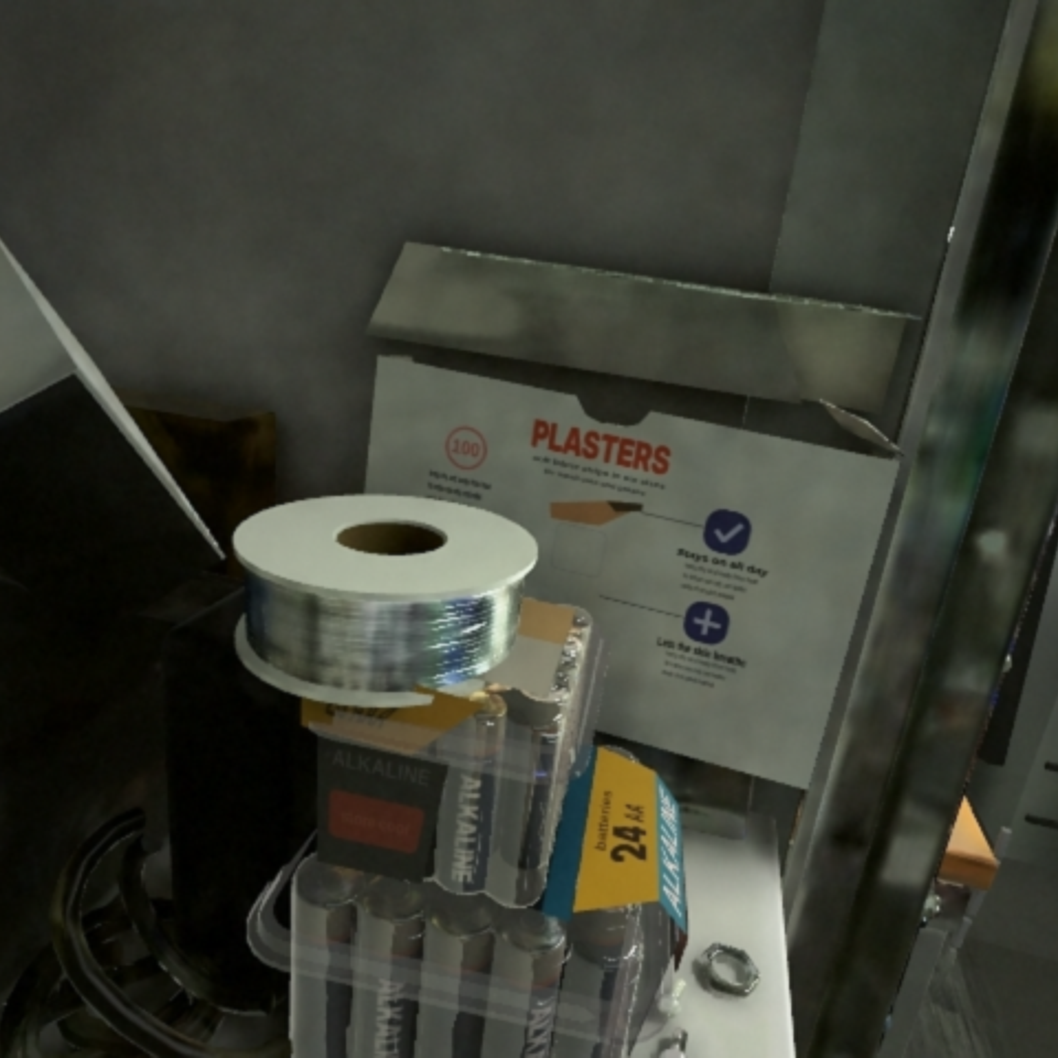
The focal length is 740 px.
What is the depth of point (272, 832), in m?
0.160
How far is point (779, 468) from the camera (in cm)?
20.0
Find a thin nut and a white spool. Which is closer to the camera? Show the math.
Thin nut: pixel (748, 981), depth ≈ 19.5 cm
White spool: pixel (446, 565), depth ≈ 13.8 cm
Compare the depths: 13.8 < 19.5
Closer: white spool
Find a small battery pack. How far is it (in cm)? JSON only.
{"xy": [411, 792], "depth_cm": 13.8}
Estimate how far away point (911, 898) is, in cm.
23.4
